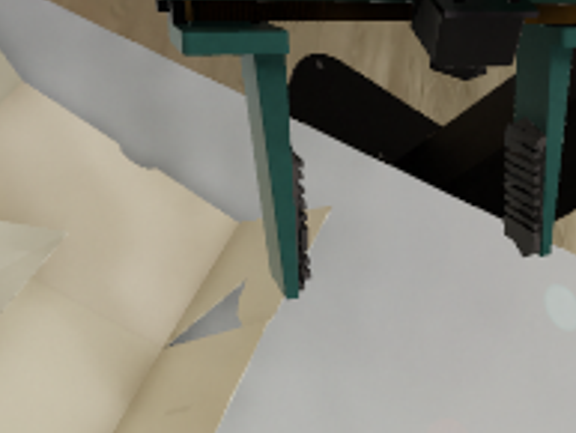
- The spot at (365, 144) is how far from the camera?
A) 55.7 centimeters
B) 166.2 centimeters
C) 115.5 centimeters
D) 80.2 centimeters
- C) 115.5 centimeters
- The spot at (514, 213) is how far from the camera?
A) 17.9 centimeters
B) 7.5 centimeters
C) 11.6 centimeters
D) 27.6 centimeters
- D) 27.6 centimeters
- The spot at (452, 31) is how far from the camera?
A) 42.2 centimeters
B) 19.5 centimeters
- B) 19.5 centimeters
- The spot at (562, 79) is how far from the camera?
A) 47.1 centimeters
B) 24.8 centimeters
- B) 24.8 centimeters
